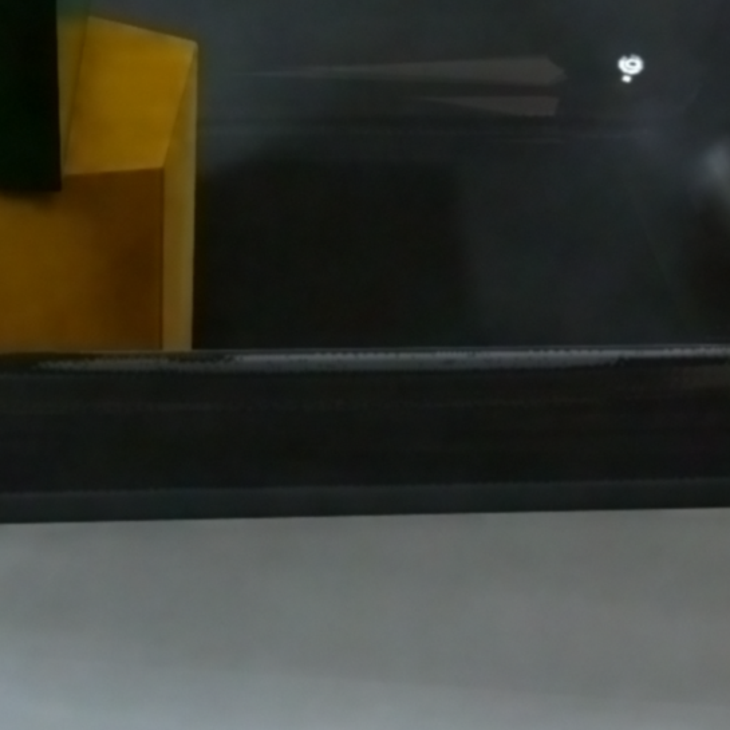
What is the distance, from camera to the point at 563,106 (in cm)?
26.7

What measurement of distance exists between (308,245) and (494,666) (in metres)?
0.147

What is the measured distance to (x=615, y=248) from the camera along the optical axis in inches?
9.64

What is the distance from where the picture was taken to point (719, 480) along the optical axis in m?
0.107

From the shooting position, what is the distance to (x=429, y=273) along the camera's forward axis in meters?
0.237

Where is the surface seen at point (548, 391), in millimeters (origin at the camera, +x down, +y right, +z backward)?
(1, 10, -107)

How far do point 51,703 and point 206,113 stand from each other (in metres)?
0.175

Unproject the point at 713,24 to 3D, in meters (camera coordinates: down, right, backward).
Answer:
(-0.043, 0.045, -0.261)

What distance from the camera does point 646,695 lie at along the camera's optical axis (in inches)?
3.76

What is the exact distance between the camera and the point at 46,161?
168mm

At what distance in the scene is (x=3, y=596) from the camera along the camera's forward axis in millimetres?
98

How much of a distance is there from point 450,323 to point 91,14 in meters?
0.067

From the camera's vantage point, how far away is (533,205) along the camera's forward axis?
252mm

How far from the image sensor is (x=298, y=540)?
0.103m

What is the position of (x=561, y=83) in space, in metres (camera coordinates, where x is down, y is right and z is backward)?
(-0.037, 0.026, -0.268)
